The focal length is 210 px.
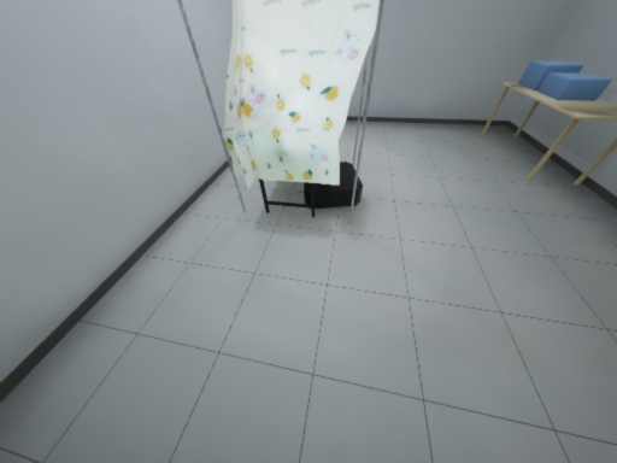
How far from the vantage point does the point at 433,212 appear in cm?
221.2

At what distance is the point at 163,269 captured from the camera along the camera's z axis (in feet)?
5.891

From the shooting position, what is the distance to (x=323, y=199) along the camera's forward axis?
217.9 cm

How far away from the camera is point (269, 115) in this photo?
1.567 meters

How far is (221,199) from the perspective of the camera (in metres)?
2.499

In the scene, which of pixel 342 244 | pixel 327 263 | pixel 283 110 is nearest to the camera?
pixel 283 110

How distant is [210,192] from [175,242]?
33.39 inches

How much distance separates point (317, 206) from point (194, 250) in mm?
1258

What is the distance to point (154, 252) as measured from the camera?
1.935 meters

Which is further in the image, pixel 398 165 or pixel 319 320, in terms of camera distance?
pixel 398 165

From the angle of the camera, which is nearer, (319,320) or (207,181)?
(319,320)

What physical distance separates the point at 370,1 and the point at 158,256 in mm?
2323

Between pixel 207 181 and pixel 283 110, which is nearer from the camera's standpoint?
pixel 283 110

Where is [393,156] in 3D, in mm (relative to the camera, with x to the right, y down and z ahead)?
(1272, -1128, 3161)

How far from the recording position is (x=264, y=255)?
6.151 ft

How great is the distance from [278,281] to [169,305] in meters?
0.816

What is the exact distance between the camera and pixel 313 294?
1.585 metres

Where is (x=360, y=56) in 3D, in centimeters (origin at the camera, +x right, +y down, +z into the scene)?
(30.4, -101.8, 122.5)

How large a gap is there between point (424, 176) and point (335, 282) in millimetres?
2009

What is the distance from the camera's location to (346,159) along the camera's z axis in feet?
10.249

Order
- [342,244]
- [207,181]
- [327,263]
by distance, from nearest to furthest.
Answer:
1. [327,263]
2. [342,244]
3. [207,181]

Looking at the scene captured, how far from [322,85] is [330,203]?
3.557 feet

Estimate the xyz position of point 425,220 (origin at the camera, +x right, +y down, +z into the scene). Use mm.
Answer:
(1189, -116, 2136)
